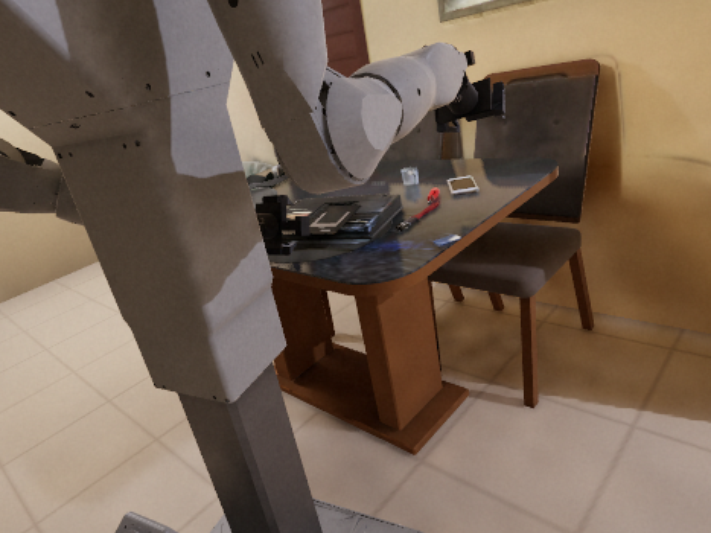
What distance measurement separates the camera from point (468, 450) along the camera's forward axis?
61.85 inches

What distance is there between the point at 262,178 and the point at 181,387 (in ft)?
4.68

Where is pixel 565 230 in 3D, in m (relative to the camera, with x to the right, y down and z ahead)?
(0.708, -0.121, 1.758)

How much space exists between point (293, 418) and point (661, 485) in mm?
1130

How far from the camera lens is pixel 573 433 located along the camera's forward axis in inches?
61.78

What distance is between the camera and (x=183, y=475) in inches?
65.16

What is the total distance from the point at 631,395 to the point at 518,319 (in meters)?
0.58

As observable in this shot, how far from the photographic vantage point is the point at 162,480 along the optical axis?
1651mm

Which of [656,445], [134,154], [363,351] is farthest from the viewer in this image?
[363,351]

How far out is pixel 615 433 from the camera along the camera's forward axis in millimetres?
1545

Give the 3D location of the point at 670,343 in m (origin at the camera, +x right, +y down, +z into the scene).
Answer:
(1.122, 0.276, 1.883)

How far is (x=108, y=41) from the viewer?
0.50 meters

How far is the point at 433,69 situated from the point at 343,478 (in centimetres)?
124.8

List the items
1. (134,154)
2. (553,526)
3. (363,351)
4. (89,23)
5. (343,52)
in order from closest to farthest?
(89,23), (134,154), (553,526), (363,351), (343,52)

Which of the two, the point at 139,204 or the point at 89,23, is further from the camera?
the point at 139,204

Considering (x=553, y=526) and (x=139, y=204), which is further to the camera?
(x=553, y=526)

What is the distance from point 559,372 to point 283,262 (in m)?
1.18

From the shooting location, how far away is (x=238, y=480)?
81.2cm

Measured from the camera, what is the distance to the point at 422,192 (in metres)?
1.47

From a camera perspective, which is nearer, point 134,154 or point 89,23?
point 89,23

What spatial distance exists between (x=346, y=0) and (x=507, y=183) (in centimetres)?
153.9

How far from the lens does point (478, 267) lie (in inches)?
63.78

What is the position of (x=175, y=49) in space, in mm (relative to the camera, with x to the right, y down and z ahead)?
(-214, -258, 577)
